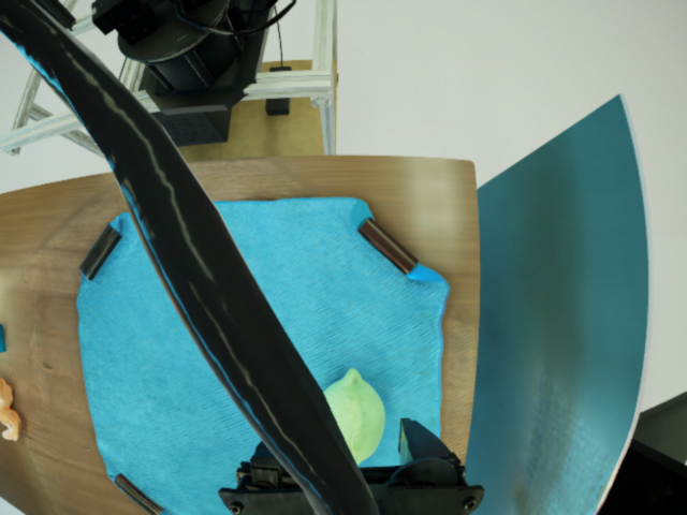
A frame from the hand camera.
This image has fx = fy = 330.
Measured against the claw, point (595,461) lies right.
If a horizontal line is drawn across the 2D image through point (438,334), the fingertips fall below it.
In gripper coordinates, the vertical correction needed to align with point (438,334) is 0.05 meters up.
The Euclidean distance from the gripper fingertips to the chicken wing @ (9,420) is 0.37 meters.
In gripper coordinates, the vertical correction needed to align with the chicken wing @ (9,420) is 0.07 meters down.
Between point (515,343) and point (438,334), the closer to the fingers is point (438,334).
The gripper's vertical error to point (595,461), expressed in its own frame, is 0.07 meters down.
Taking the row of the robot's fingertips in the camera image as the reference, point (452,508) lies below it.
